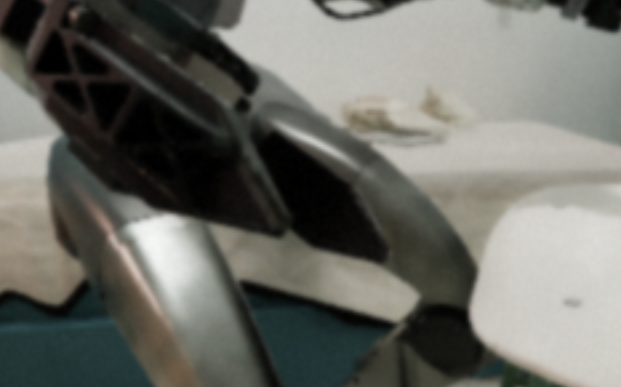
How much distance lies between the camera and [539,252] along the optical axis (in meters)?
0.37

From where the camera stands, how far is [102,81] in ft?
0.36

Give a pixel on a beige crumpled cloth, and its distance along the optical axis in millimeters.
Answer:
(366, 116), 1208 millimeters

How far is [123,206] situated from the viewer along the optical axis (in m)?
0.34

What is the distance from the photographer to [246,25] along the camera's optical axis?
164.9 centimetres

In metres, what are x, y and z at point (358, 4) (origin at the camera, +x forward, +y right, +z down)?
(1.663, 0.155, -0.577)

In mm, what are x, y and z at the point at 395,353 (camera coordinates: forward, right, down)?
(576, 109, 210)

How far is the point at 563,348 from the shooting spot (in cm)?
22.9

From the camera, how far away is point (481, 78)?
174.4cm

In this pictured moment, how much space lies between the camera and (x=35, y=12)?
17.2 centimetres

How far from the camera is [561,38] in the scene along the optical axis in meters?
1.74
